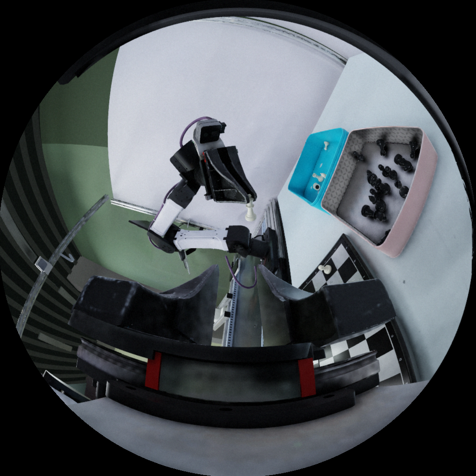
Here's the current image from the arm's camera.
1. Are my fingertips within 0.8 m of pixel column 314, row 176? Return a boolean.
true
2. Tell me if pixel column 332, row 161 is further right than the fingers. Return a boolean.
true
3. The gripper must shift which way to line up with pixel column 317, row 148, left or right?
right
